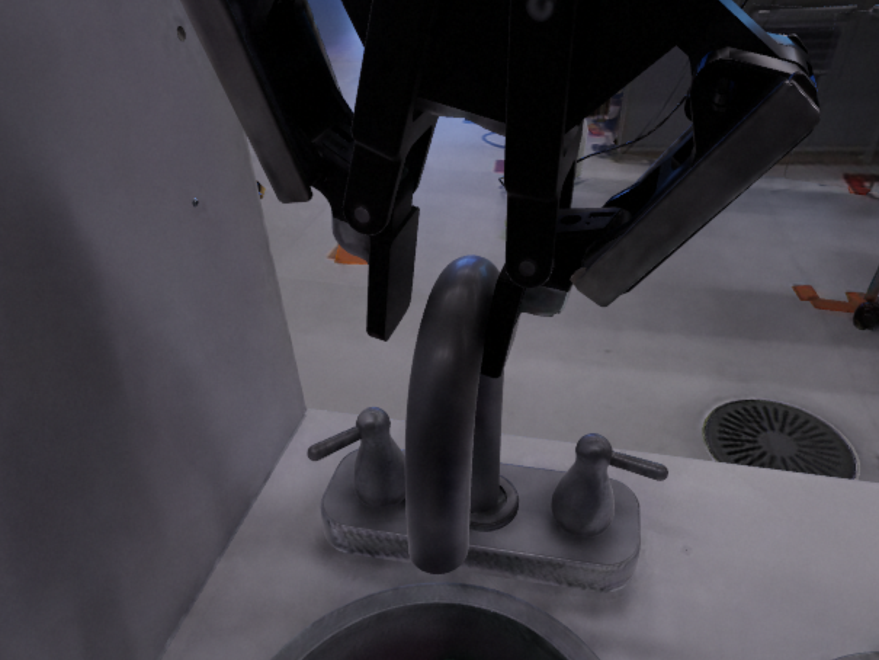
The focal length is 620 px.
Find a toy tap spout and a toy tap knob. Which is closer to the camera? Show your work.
Toy tap spout: pixel (459, 423), depth ≈ 16.6 cm
Toy tap knob: pixel (581, 496), depth ≈ 27.6 cm
Compare the depths: 16.6 < 27.6
Closer to the camera: toy tap spout
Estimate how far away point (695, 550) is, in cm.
30.6
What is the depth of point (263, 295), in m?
0.316
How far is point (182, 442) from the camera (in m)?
0.261
